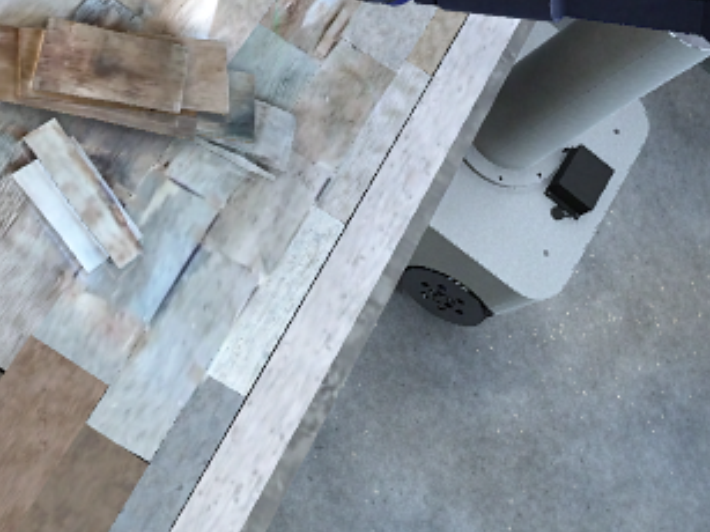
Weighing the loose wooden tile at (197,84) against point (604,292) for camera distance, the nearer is the loose wooden tile at (197,84).
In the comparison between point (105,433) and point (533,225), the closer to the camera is point (105,433).
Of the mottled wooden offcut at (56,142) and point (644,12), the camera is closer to point (644,12).
